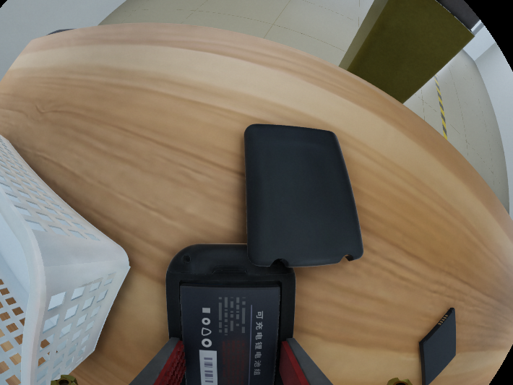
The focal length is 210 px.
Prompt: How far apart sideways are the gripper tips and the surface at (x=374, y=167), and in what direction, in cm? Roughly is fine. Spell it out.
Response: Ten centimetres to the right

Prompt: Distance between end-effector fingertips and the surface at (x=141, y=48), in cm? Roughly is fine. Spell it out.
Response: Twenty-six centimetres

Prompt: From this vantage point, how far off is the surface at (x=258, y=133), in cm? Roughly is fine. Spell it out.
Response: Twelve centimetres

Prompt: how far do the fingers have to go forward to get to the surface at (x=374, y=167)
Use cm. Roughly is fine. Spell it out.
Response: Two centimetres

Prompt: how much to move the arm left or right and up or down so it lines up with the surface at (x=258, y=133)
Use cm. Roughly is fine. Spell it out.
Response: Two centimetres to the right, then thirteen centimetres up

